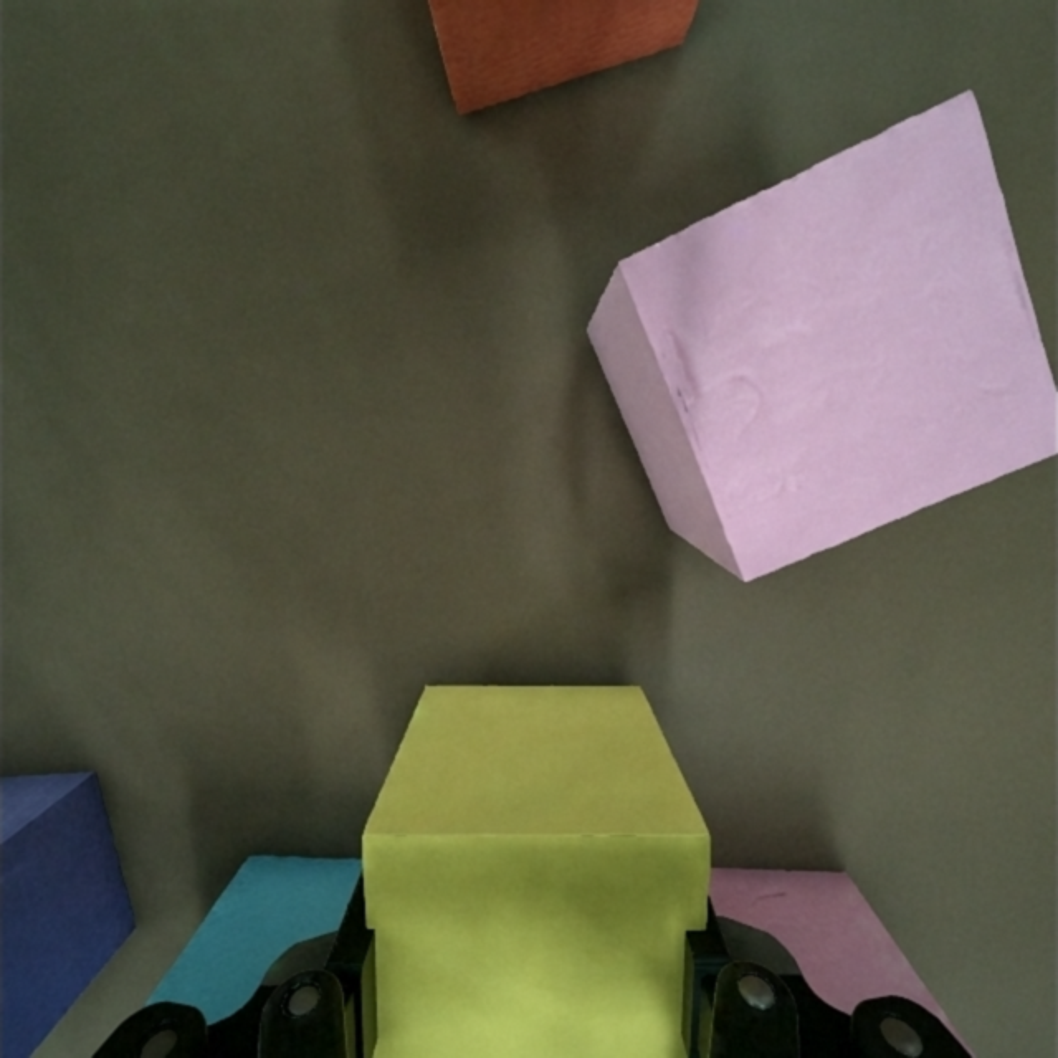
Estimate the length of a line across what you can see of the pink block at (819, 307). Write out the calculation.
Physical span ≈ 6.0 cm
Edge pixels: (769, 188), (906, 515)
Span in the image = √((906 − 769)² + (515 − 188)²) = 355 px
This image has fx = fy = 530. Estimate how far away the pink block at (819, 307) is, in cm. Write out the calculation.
Depth = focal length × physical span ÷ span in the image = 530 × 6.0 ÷ 355 = 9.0 cm
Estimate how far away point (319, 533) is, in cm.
15.9
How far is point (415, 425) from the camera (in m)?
0.15
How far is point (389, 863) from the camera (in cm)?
9.5
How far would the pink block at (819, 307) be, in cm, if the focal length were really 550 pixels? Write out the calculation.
Depth = focal length × physical span ÷ span in the image = 550 × 6.0 ÷ 355 = 9.3 cm
